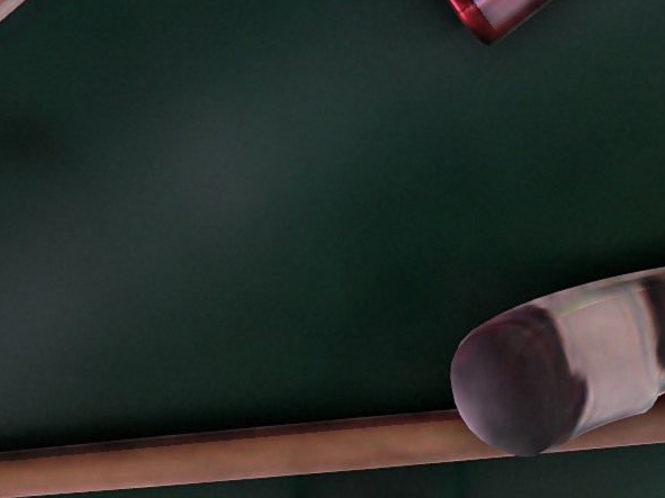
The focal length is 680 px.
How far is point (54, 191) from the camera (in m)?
0.079
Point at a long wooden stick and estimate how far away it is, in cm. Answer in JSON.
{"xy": [382, 441], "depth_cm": 9.2}
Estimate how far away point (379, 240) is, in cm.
8.3
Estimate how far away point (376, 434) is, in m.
0.093
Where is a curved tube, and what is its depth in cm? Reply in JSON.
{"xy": [616, 326], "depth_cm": 7.4}
